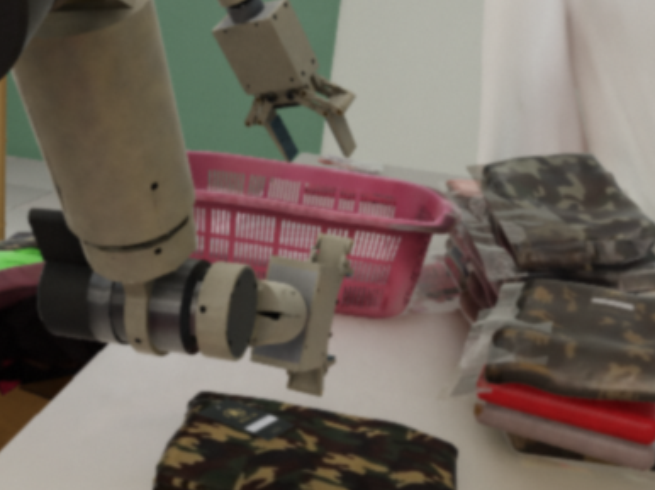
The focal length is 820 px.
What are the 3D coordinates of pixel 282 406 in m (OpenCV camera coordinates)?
(-0.049, 0.174, 0.878)

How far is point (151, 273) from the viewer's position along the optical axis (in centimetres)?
43.5

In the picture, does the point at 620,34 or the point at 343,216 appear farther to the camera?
the point at 343,216

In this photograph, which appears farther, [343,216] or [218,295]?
[343,216]

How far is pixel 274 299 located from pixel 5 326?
698 millimetres

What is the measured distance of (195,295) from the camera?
0.456 meters

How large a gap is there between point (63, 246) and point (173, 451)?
0.339 meters

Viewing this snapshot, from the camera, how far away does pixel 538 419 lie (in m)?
0.874

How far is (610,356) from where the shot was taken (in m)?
0.854

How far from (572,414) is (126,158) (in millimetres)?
624

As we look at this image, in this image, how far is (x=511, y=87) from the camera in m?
1.993

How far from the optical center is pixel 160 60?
380 mm

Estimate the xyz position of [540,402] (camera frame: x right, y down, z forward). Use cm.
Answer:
(22.5, 16.7, 86.3)

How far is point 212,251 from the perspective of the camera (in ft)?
4.127

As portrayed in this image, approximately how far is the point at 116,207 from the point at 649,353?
648 millimetres

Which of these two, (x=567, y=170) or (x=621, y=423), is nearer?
(x=621, y=423)

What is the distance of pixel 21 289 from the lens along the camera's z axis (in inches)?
43.20
